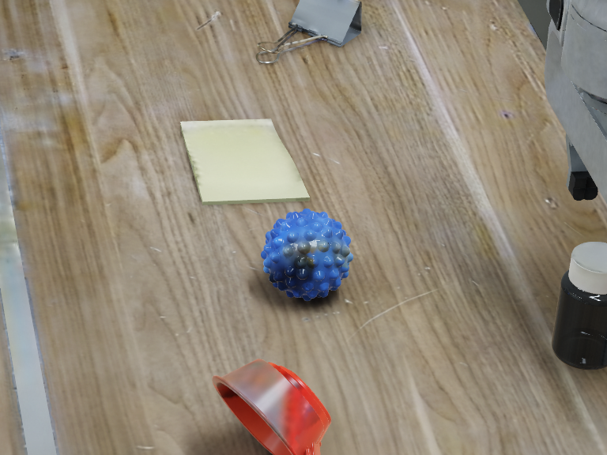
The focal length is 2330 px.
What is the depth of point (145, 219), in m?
1.682
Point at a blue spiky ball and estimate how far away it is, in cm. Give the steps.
Position in the image: (304, 265)
Edges: (278, 289), (335, 220)
Apparent size = √((335 − 278)² + (289 − 220)²) = 89 px
Real size ≈ 6.1 cm
Depth = focal length × real size ÷ apparent size = 2330 × 6.1 ÷ 89 = 159.7 cm
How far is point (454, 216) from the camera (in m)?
1.713
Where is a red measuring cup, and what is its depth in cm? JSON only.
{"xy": [284, 400], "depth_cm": 140.2}
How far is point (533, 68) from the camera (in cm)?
191.3
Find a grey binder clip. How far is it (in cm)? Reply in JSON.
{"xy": [344, 28], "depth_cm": 192.1}
